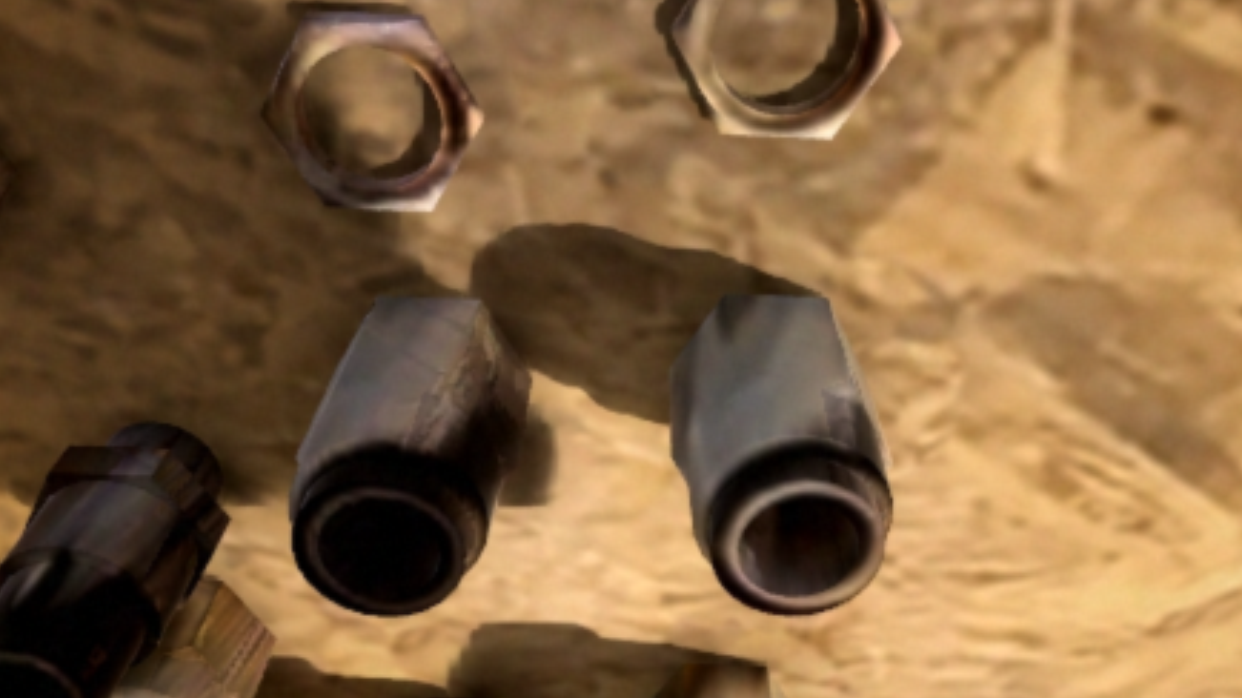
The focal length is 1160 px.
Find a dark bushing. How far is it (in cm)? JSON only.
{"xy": [155, 499], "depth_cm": 16.6}
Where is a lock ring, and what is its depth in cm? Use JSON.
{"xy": [837, 104], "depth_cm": 15.0}
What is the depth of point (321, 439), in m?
0.143
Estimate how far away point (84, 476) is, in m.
0.164
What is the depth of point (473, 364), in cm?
15.7
